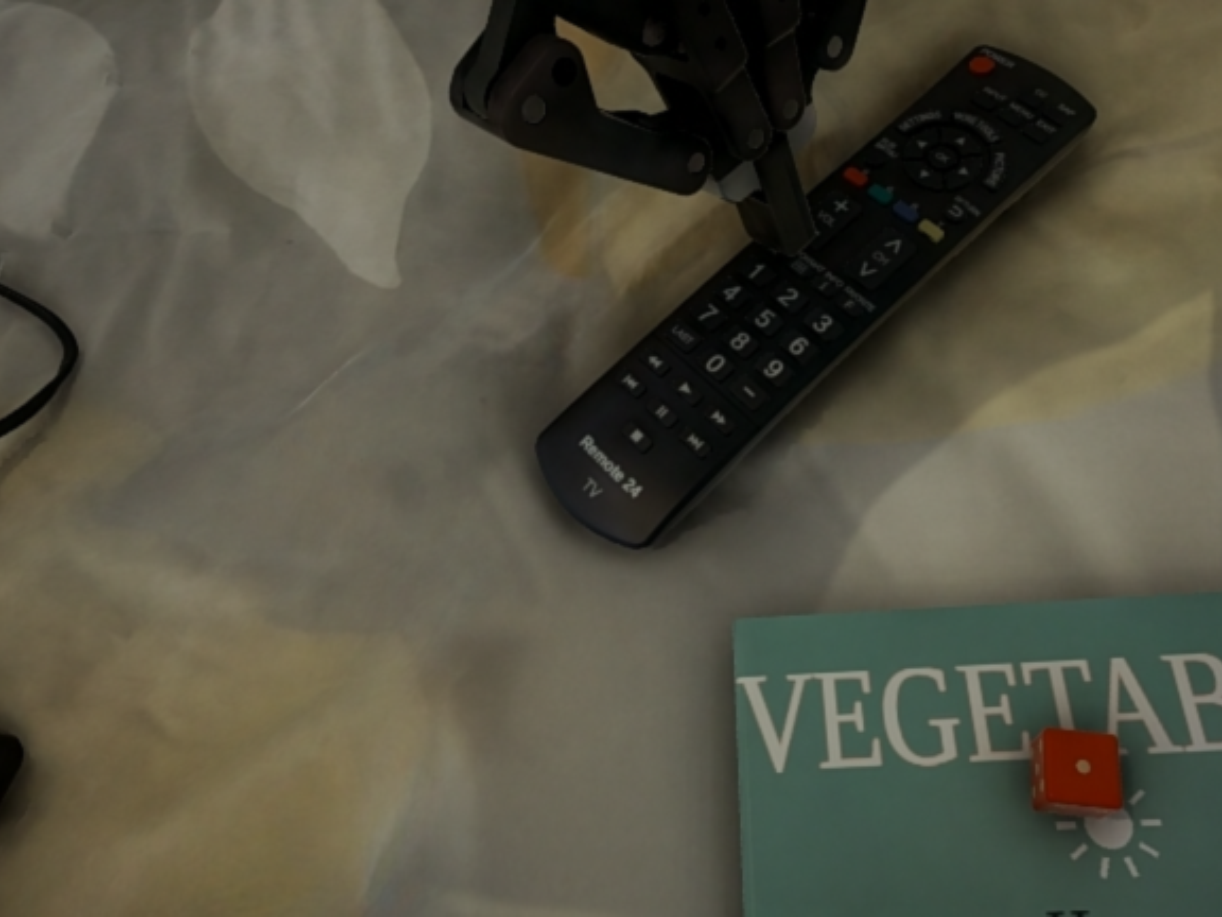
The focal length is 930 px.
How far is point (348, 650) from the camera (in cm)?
26.2
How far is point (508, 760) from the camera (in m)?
0.237
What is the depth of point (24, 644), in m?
0.275
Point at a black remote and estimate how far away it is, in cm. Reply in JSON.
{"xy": [754, 364], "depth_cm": 27.9}
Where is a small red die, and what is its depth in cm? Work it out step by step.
Position in the image: (1057, 784)
Opposite edges: (1031, 773), (1120, 773)
Apparent span = 1120 - 1031 = 89 px
Physical span ≈ 1.8 cm
Depth = focal length * physical span / apparent span = 930 * 1.8 / 89 = 18.8 cm
